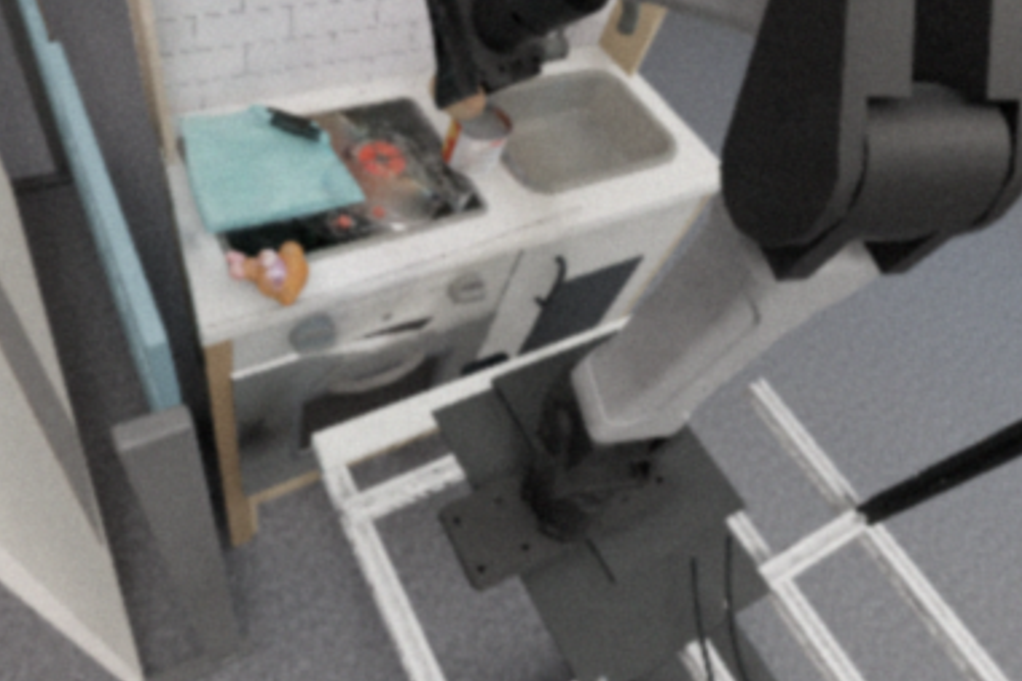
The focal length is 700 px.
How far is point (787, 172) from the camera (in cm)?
26.0
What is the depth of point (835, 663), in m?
0.577
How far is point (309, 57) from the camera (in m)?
0.769
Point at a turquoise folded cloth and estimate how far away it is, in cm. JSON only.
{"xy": [288, 148], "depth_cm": 71.4}
